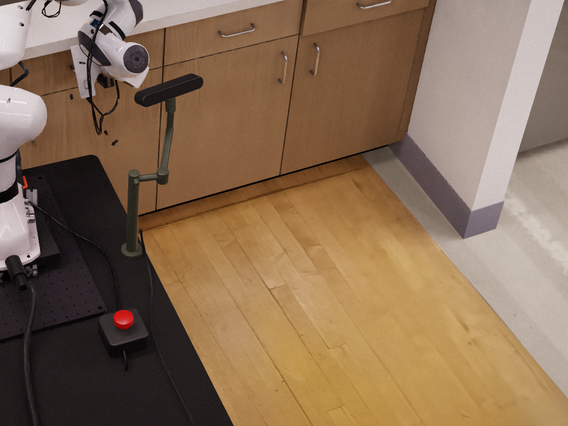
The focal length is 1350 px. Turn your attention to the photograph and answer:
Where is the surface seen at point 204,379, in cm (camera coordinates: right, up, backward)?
(-16.7, -35.2, -285.5)

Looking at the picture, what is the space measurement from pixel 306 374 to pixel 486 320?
0.60 m

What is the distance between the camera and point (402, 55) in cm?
417.5

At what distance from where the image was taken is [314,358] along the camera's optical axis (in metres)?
3.90

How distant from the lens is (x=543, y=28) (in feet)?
12.34

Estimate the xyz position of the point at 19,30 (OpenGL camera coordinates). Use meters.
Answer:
(-0.546, 0.378, -2.786)

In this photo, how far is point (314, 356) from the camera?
153.73 inches

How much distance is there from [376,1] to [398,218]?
76.2 cm

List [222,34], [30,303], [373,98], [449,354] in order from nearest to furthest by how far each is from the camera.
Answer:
1. [30,303]
2. [222,34]
3. [449,354]
4. [373,98]

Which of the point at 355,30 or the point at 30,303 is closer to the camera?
the point at 30,303

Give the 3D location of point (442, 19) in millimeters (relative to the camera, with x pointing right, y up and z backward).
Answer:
(479, 584, -4076)

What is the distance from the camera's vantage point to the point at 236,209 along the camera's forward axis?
4.29 metres

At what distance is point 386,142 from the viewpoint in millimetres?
4434

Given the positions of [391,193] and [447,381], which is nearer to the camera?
[447,381]

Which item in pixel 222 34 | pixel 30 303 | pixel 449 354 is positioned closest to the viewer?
pixel 30 303

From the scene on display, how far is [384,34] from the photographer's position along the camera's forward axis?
4.07 metres

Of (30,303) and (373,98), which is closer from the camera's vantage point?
(30,303)

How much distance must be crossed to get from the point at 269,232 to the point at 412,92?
64.6cm

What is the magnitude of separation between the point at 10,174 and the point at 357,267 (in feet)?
5.02

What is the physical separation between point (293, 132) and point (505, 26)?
0.76 meters

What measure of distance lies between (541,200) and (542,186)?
69mm

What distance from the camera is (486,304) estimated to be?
4.12m

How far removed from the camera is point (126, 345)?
2853mm
